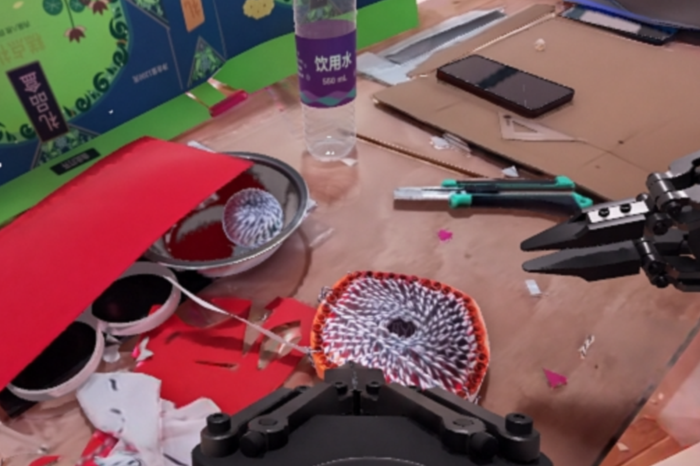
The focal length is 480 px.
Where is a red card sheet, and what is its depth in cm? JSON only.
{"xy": [53, 271], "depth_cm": 40.5}
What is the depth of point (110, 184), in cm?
48.1
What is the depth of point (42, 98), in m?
0.537
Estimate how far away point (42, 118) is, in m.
0.550
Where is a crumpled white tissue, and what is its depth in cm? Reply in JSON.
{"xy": [163, 431], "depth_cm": 32.2}
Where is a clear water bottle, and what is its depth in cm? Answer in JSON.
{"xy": [326, 13], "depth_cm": 44.1}
